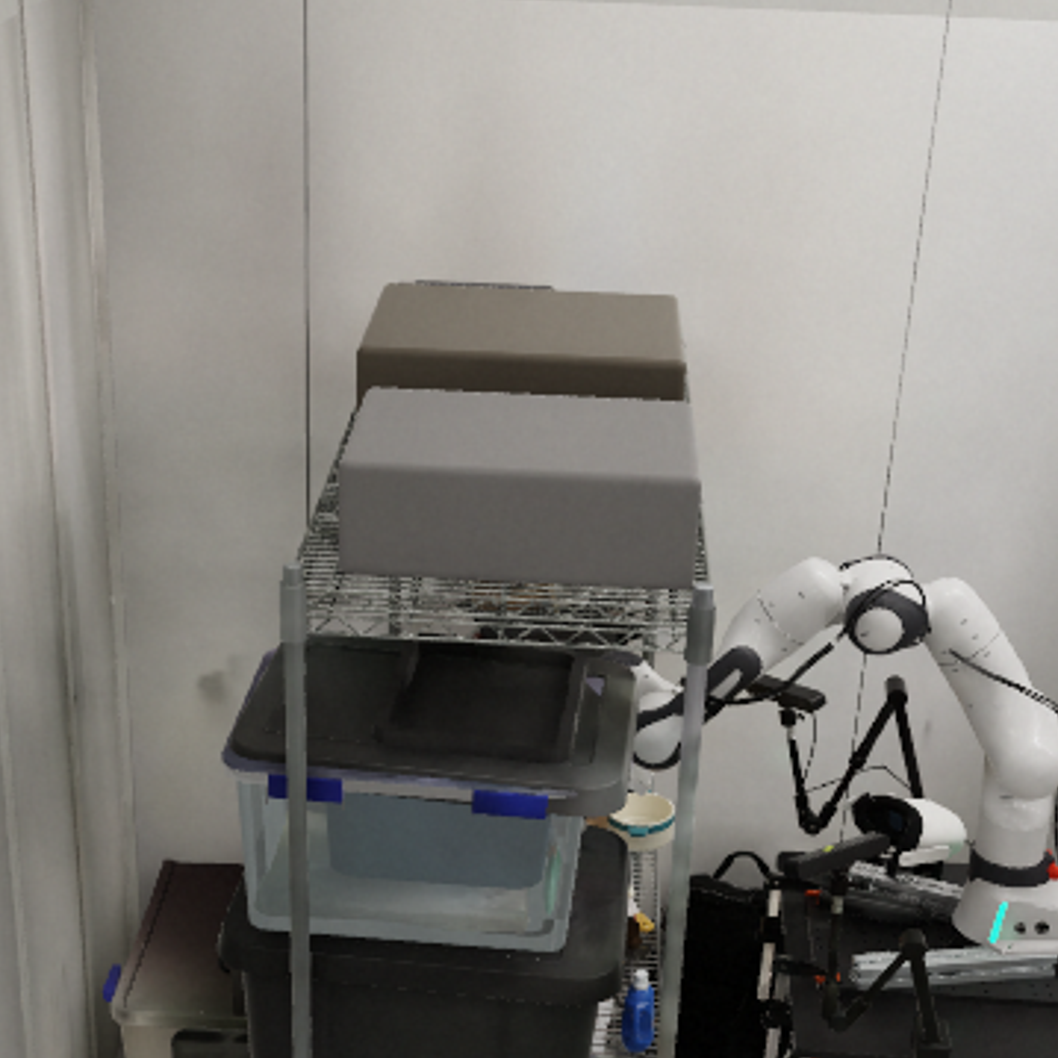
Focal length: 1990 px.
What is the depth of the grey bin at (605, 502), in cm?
245.9
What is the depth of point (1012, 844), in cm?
312.4
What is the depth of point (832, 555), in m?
3.926
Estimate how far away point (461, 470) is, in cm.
244.6
